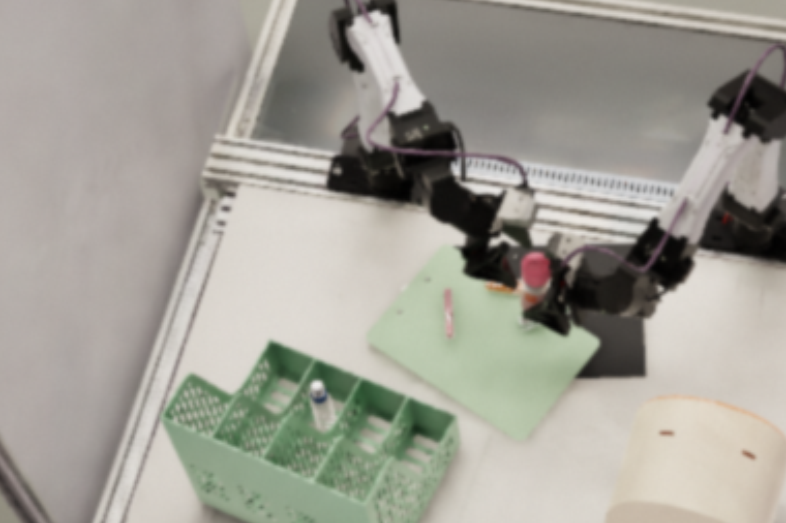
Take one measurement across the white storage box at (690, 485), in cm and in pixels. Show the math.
Real size: about 22.1 cm
Opposite edges: (620, 465), (775, 510)
Apparent size = sqrt((775 - 620)^2 + (510 - 465)^2) = 161 px
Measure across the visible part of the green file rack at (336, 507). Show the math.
Real size: about 41.4 cm
Opposite edges: (176, 391), (428, 502)
Apparent size = sqrt((428 - 176)^2 + (502 - 391)^2) = 275 px
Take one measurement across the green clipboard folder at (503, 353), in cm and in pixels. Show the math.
Real size: about 31.5 cm
Opposite edges: (402, 287), (562, 392)
Apparent size = sqrt((562 - 402)^2 + (392 - 287)^2) = 191 px
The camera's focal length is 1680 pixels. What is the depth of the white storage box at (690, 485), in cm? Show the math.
Depth = focal length * real size / apparent size = 1680 * 22.1 / 161 = 230.6 cm
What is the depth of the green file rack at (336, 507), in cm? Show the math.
Depth = focal length * real size / apparent size = 1680 * 41.4 / 275 = 252.9 cm
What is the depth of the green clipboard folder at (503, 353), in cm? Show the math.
Depth = focal length * real size / apparent size = 1680 * 31.5 / 191 = 277.1 cm
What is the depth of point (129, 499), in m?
2.604
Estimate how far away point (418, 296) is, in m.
2.699
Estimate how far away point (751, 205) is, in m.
2.560
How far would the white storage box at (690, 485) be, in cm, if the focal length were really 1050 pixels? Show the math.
Depth = focal length * real size / apparent size = 1050 * 22.1 / 161 = 144.1 cm
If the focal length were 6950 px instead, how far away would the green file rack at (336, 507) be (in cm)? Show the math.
Depth = focal length * real size / apparent size = 6950 * 41.4 / 275 = 1046.3 cm
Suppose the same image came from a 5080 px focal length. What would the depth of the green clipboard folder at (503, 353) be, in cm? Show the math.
Depth = focal length * real size / apparent size = 5080 * 31.5 / 191 = 837.8 cm
